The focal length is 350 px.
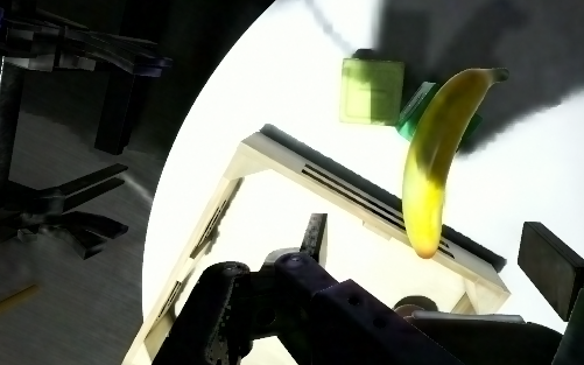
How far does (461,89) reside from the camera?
239 mm

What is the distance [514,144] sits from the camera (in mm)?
320

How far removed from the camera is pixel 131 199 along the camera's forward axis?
1.277 metres

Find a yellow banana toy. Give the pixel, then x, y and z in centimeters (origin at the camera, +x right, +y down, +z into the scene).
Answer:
(435, 162), at (11.2, -1.5, 25.3)

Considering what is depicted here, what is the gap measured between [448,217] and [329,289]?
1.027ft

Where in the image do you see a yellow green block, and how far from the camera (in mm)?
[379, 95], 281 mm

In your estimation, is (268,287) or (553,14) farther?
(553,14)

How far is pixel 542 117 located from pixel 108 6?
119.7 cm

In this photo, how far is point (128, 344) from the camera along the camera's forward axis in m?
1.470

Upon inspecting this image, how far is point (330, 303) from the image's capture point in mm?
85

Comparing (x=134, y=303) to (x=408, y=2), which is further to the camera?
(x=134, y=303)

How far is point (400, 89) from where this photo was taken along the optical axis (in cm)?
27.6

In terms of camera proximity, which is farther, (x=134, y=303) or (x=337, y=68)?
(x=134, y=303)

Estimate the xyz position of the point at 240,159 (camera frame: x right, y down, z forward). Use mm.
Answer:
(-42, -23, 321)

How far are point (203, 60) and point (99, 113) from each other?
0.383 m

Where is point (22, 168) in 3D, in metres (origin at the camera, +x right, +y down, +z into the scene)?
(-0.861, -0.059, 1.310)

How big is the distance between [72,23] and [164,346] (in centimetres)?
42.1

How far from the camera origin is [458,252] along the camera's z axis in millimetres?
346

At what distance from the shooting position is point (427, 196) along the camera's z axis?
10.44 inches
